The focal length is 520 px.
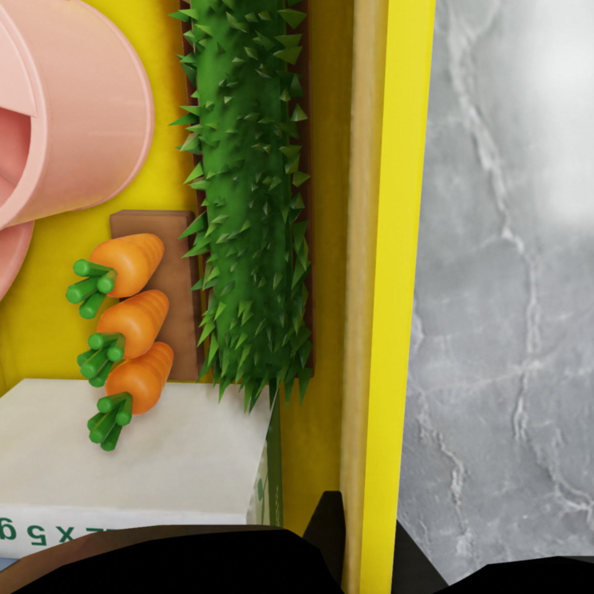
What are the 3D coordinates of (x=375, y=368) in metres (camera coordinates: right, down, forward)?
(0.010, 0.009, 0.069)

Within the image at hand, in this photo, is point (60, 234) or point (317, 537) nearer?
point (317, 537)

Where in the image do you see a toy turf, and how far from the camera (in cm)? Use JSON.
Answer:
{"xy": [265, 153], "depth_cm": 12.0}

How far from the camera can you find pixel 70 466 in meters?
0.13

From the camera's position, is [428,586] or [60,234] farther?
[60,234]

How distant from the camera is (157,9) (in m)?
0.13

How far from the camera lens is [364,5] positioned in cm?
7.8

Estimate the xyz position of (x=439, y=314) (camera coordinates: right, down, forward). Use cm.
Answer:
(4.8, 0.6, 17.7)

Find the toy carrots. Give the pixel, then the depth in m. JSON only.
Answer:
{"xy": [154, 284], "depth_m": 0.148}

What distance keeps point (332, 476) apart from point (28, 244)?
0.381 ft

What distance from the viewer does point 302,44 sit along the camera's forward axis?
122 mm

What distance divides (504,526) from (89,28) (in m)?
0.22

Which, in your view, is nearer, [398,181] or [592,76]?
[398,181]

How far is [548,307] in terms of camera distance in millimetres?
175

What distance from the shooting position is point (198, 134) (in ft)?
0.41

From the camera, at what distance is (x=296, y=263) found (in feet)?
0.43

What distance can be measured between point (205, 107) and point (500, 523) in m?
0.19

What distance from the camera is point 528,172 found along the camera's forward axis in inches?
6.27

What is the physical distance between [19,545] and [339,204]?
113mm
